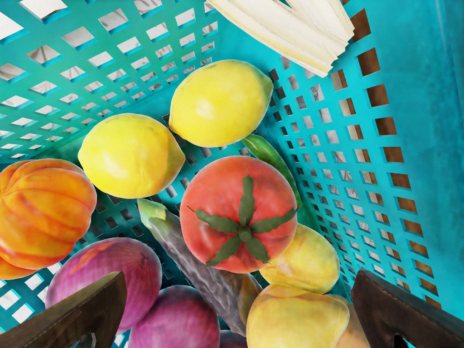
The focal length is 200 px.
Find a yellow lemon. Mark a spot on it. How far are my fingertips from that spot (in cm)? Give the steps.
Where the fingertips would meet: pixel (239, 281), depth ≈ 7.8 cm
Yellow lemon: pixel (117, 150), depth ≈ 10.5 cm
Ahead = object depth − fingertip depth = 10.5 − 7.8 = 2.7 cm
Right of the fingertips ≈ -6.4 cm
Down from the fingertips ≈ -5.5 cm
Total distance = √(ahead² + right² + down²) = √(2.7² + (-6.4)² + (-5.5)²) = 8.9 cm
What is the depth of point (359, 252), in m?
0.147
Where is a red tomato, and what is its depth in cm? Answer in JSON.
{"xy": [232, 203], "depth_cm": 10.1}
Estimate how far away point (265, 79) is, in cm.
11.3
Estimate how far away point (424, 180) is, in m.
0.080
